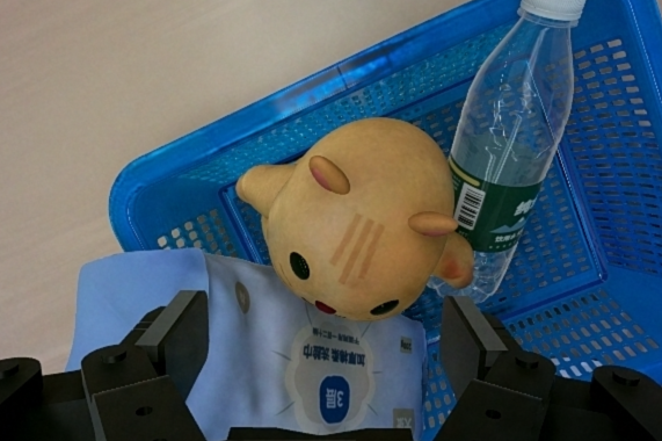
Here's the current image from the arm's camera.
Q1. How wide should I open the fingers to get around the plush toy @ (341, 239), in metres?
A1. About 0.097 m.

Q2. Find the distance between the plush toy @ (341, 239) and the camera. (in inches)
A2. That's 8.5 in.

